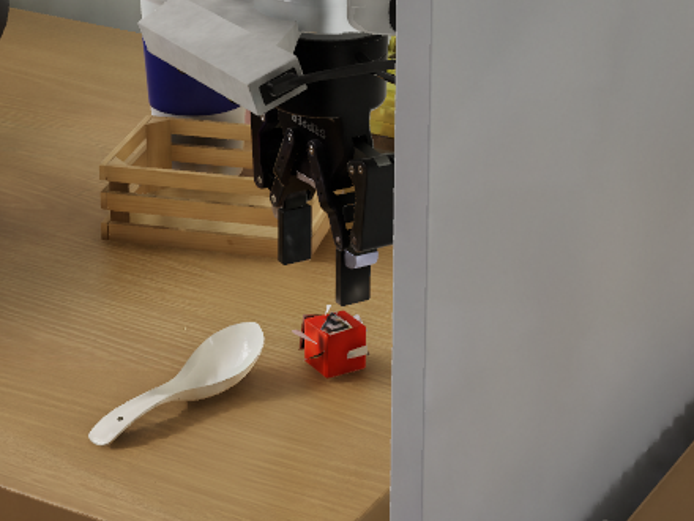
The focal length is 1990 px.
Operator: how much further back is the spot at pixel <24, 86> compared to the white spoon @ <216, 376>
Answer in centimeters. Reply in plain English.
Robot: Close to 51.3 cm.
Operator: In three-dimensional space, how far apart are the wooden container @ <156, 221> and the spot at pixel <414, 207> (centimeters)? Reply in plain English.
Robot: About 60.2 cm apart.
Operator: Where along the depth axis is the wooden container @ <156, 221>, counting from the camera (centimeters)? Reply in plain English.
Robot: Looks like 149.7 cm.
Operator: From the white spoon @ <216, 376>, how far is the spot at pixel <511, 24> (centimeters)? Reply in plain English.
Robot: Estimated: 40.5 cm.
Operator: Give the depth of the spot at pixel <661, 37> relative to the camera. Answer in centimeters. Reply in plain English.
Robot: The depth is 112.4 cm.
